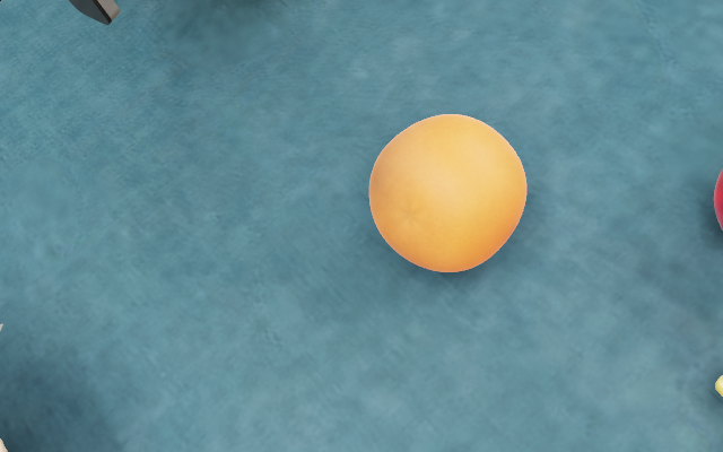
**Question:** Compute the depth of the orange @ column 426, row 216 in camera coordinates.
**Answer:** About 31.1 cm.

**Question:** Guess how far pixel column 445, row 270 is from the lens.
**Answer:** Close to 33.3 cm.

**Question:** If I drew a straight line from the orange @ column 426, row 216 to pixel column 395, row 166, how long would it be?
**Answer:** Just about 2.8 cm.

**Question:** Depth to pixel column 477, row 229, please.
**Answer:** It's 31.1 cm away.

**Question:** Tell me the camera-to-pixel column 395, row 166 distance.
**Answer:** Roughly 31.9 cm.

